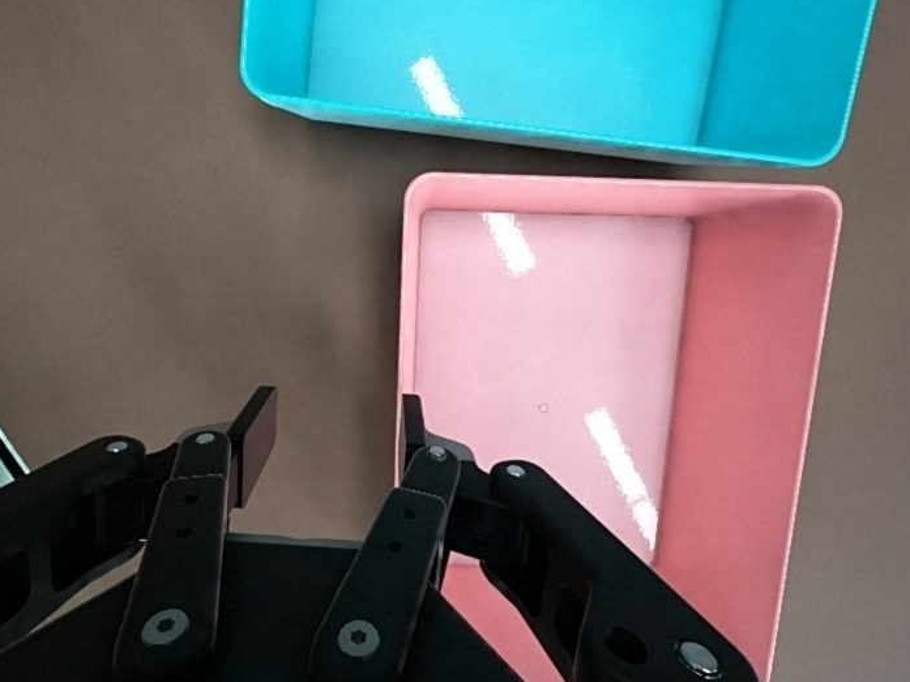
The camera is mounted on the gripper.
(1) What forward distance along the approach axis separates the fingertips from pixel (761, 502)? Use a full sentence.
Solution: The approach-axis offset between the TCP and pixel (761, 502) is 113 millimeters.
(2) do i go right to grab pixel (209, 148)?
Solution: No.
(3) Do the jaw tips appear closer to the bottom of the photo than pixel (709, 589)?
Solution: No.
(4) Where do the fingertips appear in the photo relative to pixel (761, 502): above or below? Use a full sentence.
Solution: In the photo, the fingertips are above pixel (761, 502).
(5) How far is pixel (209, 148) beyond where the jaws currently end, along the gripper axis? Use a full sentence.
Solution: For the fingertips to be even with pixel (209, 148), the arm must advance 206 millimeters.
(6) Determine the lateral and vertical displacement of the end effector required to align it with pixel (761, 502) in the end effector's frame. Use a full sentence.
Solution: Aligning the claw with pixel (761, 502) in the gripper's frame takes 253 millimeters to the right and 113 millimeters down.
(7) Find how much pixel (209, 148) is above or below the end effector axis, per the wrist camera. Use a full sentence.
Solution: On the wrist cam picture, pixel (209, 148) is away from where the fingers aim, vertically, by 113 millimeters up.
